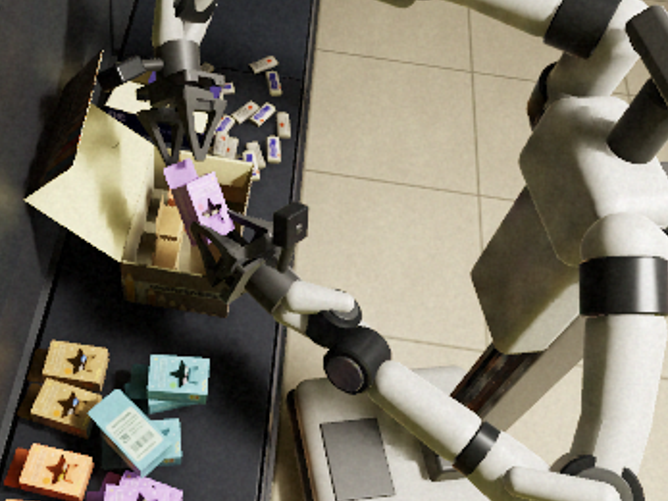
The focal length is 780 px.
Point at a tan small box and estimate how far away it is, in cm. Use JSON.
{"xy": [62, 405], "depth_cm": 102.6}
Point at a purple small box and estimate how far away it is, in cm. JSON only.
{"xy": [201, 205], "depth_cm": 93.8}
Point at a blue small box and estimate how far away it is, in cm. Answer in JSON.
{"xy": [189, 386], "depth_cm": 98.7}
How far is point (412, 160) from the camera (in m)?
2.695
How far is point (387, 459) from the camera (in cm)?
191.0
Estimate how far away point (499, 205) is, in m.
2.620
